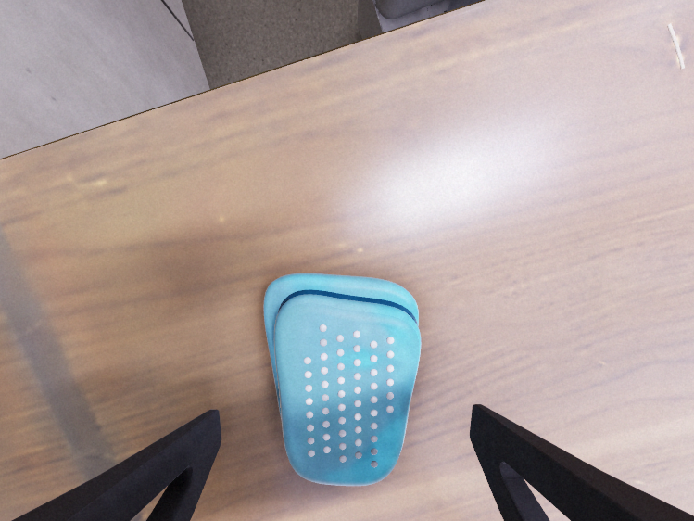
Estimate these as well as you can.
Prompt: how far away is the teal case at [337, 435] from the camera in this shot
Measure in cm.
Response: 8.6 centimetres

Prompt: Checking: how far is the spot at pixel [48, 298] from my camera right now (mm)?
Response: 103 millimetres

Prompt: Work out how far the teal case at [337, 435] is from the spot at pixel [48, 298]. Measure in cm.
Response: 15.0 centimetres

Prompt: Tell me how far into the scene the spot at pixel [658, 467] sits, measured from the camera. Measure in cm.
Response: 11.7 centimetres

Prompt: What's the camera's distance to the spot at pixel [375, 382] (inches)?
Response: 3.3 inches

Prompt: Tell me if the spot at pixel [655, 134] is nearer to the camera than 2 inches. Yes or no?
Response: no

